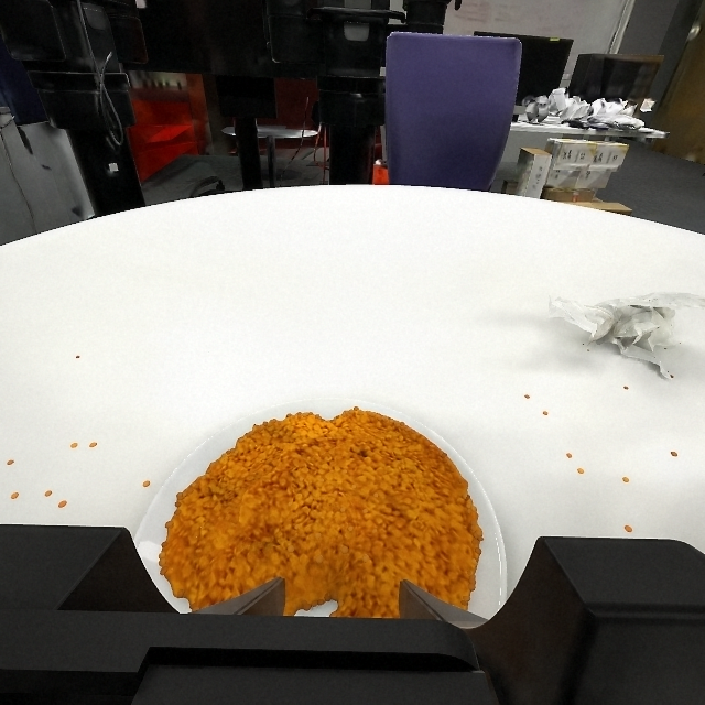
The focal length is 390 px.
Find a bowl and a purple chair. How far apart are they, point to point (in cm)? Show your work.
Bowl: at (494, 567), depth ≈ 18.7 cm
Purple chair: at (434, 109), depth ≈ 132.5 cm
Gap in the image plane ≈ 96.1 cm
Depth gap = 132.5 - 18.7 = 113.8 cm
Distance = √(gap in the image plane² + depth gap²) = √(96.1² + 113.8²) = 148.9 cm
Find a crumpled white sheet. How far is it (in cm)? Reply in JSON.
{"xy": [610, 321], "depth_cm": 37.0}
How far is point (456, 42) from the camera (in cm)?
125.2
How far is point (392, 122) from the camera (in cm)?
131.2
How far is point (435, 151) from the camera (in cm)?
139.5
